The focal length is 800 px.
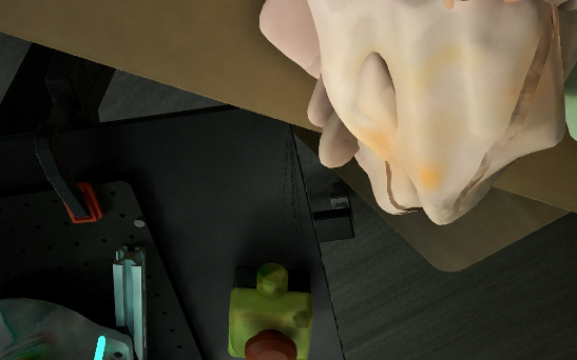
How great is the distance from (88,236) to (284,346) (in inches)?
7.74

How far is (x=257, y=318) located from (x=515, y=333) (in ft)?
4.775

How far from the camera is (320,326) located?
0.788 m

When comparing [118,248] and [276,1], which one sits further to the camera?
[118,248]

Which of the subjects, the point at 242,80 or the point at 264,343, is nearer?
the point at 242,80

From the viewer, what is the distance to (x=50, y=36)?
40.8 centimetres

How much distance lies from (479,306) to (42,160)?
151.9 cm

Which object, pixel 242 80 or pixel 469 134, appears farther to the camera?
pixel 242 80

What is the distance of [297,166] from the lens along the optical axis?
659mm

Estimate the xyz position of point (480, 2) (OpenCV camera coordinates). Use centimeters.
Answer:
(6.3, -5.9, 26.4)

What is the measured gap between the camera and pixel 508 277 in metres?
1.871

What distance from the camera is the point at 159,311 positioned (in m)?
0.756

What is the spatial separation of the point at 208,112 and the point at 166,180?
0.080 meters

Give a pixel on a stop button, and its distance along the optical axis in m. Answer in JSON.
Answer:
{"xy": [263, 318], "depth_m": 0.692}

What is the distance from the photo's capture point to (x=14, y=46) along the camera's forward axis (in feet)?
4.919

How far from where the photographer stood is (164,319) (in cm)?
76.3

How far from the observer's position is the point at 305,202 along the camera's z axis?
0.684 metres

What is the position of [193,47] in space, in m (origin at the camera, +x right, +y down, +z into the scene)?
(-0.049, -0.068, 0.411)
